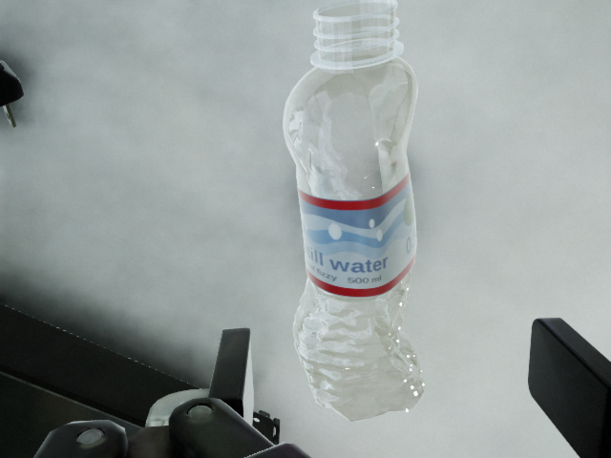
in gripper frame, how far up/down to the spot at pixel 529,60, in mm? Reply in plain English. Shift 77 millimeters up.
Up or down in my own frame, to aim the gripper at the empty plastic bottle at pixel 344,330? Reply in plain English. Go down.
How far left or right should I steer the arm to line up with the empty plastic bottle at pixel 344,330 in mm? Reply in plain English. 5 millimeters to the left, roughly.
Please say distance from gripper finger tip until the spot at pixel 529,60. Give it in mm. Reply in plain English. I estimate 137 millimeters.
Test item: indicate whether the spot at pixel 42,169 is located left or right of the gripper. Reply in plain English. My answer: left.
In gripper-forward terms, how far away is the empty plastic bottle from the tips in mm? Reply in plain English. Close to 55 millimeters.
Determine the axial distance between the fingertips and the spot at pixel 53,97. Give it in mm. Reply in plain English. Roughly 89 millimeters.
